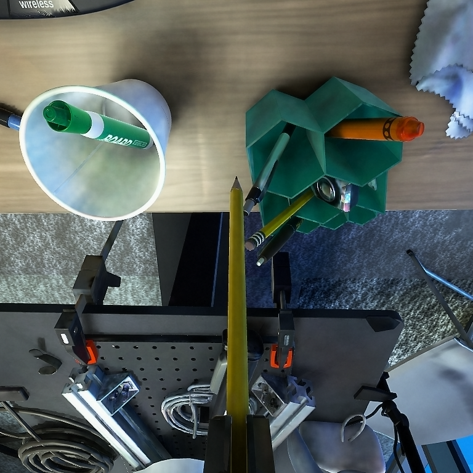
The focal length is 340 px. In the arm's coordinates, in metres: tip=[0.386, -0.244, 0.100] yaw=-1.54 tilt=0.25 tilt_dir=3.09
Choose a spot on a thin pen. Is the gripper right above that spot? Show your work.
Thin pen: at (265, 178)
Going straight down, the gripper lands at: (241, 211)
Error right in the image ≈ 0.017 m
Error up in the image ≈ 0.013 m
Image right, in the arm's axes = (cos(yaw), sin(yaw)) = (cos(-1.54), sin(-1.54)) = (0.031, -1.000)
Image up, in the arm's axes = (-sin(yaw), cos(yaw)) = (1.000, 0.031)
Move = error right × image right + error up × image up = 0.017 × (0.031, -1.000) + 0.013 × (1.000, 0.031) = (0.014, -0.017) m
Goal = tip + move = (0.386, -0.244) + (0.014, -0.017) = (0.400, -0.261) m
Length of the move = √(0.014² + (-0.017)²) = 0.022 m
Lined up (within 0.02 m)? 0.022 ≥ 0.02, so no
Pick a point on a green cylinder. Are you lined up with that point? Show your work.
Green cylinder: at (112, 132)
Going straight down, the gripper lands at: (241, 211)
Error right in the image ≈ -0.092 m
Error up in the image ≈ 0.041 m
Image right, in the arm's axes = (cos(yaw), sin(yaw)) = (cos(-1.54), sin(-1.54)) = (0.031, -1.000)
Image up, in the arm's axes = (-sin(yaw), cos(yaw)) = (1.000, 0.031)
Move = error right × image right + error up × image up = -0.092 × (0.031, -1.000) + 0.041 × (1.000, 0.031) = (0.038, 0.093) m
Goal = tip + move = (0.386, -0.244) + (0.038, 0.093) = (0.424, -0.151) m
Length of the move = √(0.038² + 0.093²) = 0.100 m
Lined up (within 0.02 m)? 0.100 ≥ 0.02, so no
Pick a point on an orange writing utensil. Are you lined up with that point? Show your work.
Orange writing utensil: at (369, 129)
Going straight down, the gripper lands at: (241, 211)
Error right in the image ≈ 0.085 m
Error up in the image ≈ 0.046 m
Image right, in the arm's axes = (cos(yaw), sin(yaw)) = (cos(-1.54), sin(-1.54)) = (0.031, -1.000)
Image up, in the arm's axes = (-sin(yaw), cos(yaw)) = (1.000, 0.031)
Move = error right × image right + error up × image up = 0.085 × (0.031, -1.000) + 0.046 × (1.000, 0.031) = (0.049, -0.084) m
Goal = tip + move = (0.386, -0.244) + (0.049, -0.084) = (0.435, -0.328) m
Length of the move = √(0.049² + (-0.084)²) = 0.097 m
Lined up (within 0.02 m)? 0.097 ≥ 0.02, so no
